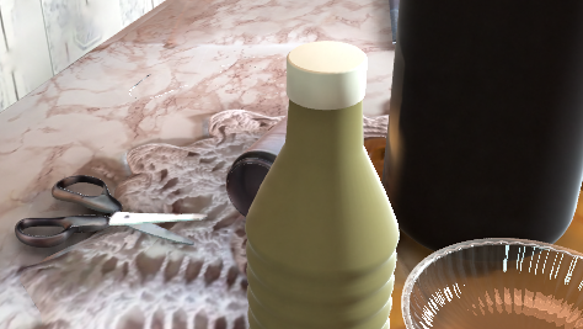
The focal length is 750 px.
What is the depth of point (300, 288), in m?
0.285
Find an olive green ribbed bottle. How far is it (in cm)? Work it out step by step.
Location: (333, 251)
Endpoints: (247, 276), (393, 276)
Size in the image = 393 - 247 = 146 px
Actual size ≈ 5.8 cm
Depth = focal length × actual size / size in the image = 750 × 5.8 / 146 = 29.8 cm
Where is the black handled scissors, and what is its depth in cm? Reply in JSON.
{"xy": [68, 226], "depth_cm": 49.7}
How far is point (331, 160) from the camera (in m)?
0.269
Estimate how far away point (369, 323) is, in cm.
29.8
